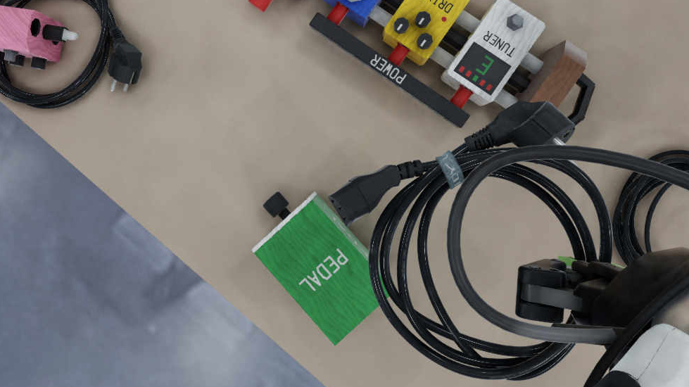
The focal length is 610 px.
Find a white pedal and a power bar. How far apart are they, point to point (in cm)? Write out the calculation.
White pedal: pixel (507, 41), depth ≈ 60.8 cm
Power bar: pixel (457, 113), depth ≈ 60.7 cm
Difference across the image ≈ 8.8 cm
Depth difference = 60.8 - 60.7 = 0.1 cm
Total distance = √(difference across the image² + depth difference²) = √(8.8² + 0.1²) = 8.8 cm
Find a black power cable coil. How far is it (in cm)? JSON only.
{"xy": [516, 118], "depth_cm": 41.0}
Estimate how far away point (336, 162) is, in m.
0.666
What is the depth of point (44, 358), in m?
1.555
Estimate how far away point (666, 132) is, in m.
0.638
